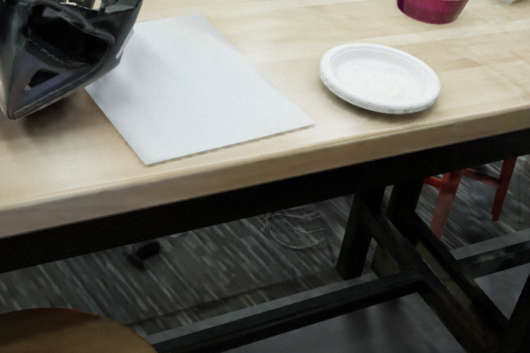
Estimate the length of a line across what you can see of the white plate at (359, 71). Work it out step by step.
Actual size ≈ 15.3 cm
Edge pixels: (319, 63), (439, 93)
Apparent size = √((439 − 319)² + (93 − 63)²) = 124 px
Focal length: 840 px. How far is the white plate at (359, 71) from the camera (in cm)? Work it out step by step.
Depth = focal length × actual size / apparent size = 840 × 15.3 / 124 = 103.6 cm
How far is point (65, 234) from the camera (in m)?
0.85
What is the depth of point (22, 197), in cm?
78.9
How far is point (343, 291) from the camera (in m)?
1.75
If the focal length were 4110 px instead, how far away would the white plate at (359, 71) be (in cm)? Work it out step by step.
Depth = focal length × actual size / apparent size = 4110 × 15.3 / 124 = 507.1 cm
